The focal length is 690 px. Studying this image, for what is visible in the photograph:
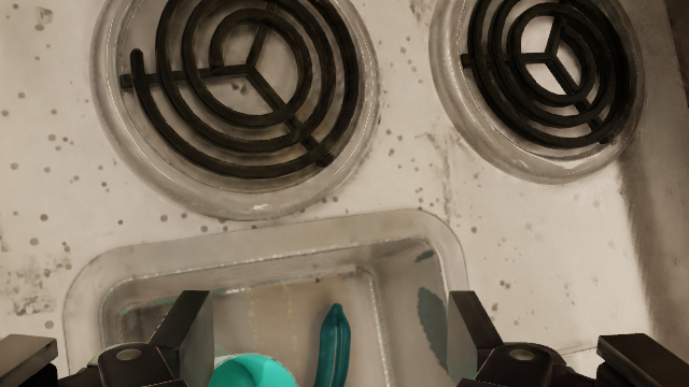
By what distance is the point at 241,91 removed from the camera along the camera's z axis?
0.313 metres

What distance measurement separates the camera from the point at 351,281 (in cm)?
39.4

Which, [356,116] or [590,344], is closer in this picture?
[356,116]

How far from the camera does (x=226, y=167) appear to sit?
29.3cm

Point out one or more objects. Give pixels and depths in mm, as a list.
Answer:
- dark teal curved toy [332,344]: 367 mm

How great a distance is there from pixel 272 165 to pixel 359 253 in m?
0.073

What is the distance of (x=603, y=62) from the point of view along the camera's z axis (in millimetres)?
378

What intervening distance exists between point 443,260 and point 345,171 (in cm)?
6.8

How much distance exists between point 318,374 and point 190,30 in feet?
0.617

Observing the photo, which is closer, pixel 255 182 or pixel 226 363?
pixel 255 182

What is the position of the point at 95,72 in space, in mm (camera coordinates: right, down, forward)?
(-105, -51, 289)

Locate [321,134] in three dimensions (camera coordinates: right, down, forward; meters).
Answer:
(-0.011, -0.027, 0.323)

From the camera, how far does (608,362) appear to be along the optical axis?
0.124 metres

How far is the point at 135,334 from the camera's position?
34.9 cm

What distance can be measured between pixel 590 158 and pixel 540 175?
0.032 m

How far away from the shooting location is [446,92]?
351 millimetres

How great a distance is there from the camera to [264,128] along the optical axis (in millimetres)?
306

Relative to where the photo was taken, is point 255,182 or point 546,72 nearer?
point 255,182
